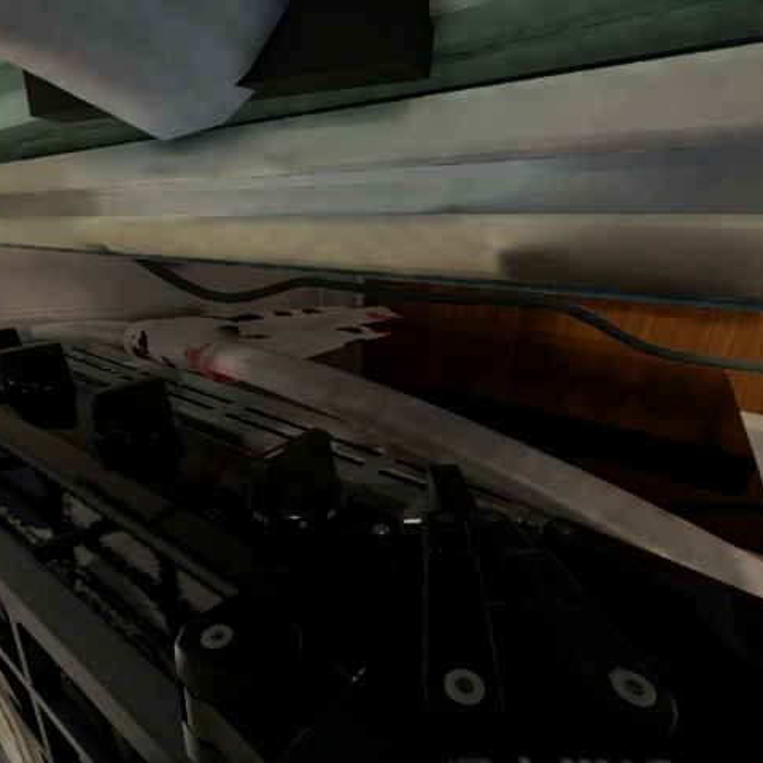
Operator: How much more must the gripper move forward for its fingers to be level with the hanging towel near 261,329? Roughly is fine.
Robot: 9 inches.
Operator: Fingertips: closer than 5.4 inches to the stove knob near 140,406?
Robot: No
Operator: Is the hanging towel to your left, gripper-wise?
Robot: Yes
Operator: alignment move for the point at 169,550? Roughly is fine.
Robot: Move 4 inches left and 1 inch down to align with the point at 169,550.
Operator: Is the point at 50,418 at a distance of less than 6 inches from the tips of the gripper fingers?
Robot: No
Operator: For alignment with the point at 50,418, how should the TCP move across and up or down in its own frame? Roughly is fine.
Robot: The sideways and vertical offset from the gripper's axis to the point at 50,418 is 11 inches left and 1 inch down.
